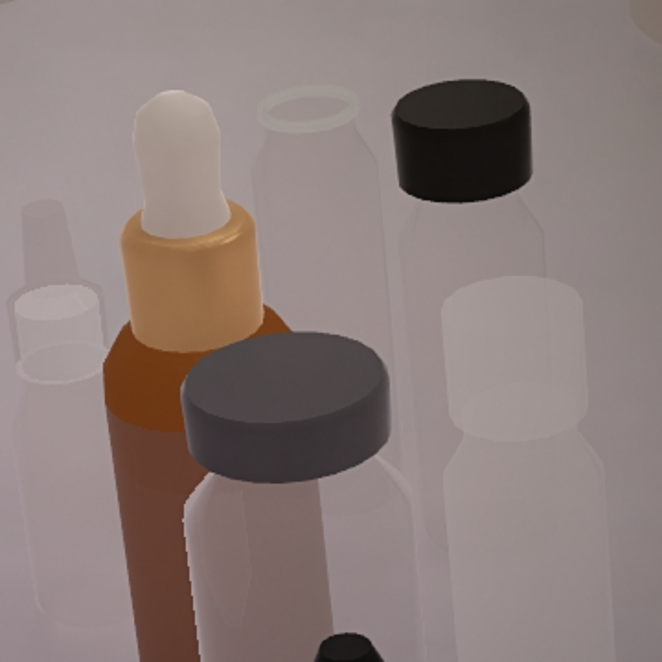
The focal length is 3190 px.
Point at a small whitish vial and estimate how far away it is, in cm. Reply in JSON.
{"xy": [521, 326], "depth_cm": 37.8}
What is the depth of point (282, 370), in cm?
39.1
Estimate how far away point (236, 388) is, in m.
0.39
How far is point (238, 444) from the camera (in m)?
0.38
